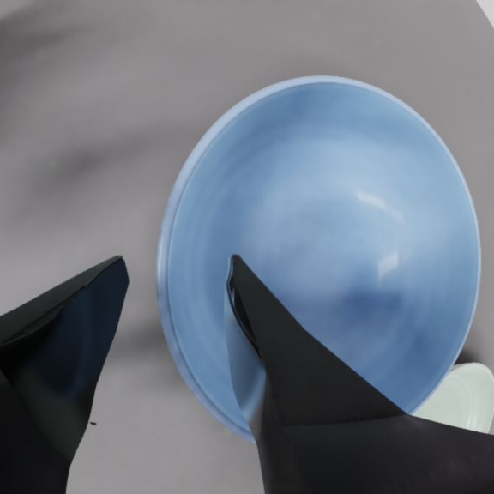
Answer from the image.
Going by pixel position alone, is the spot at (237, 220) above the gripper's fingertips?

yes

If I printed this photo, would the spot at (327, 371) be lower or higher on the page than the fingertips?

lower

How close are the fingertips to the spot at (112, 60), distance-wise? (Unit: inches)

5 inches

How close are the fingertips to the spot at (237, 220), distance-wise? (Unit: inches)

2 inches

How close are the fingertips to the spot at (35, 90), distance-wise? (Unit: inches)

5 inches

